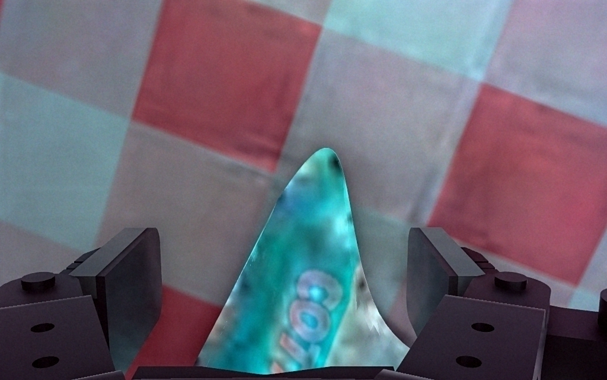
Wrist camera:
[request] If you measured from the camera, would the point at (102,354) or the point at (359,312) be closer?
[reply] the point at (102,354)
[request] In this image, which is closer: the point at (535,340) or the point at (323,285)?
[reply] the point at (535,340)
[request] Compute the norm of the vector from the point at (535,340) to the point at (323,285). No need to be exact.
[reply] 8 centimetres
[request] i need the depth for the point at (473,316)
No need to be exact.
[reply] 7 centimetres
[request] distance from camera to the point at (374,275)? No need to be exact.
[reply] 16 centimetres
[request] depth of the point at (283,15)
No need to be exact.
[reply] 15 centimetres
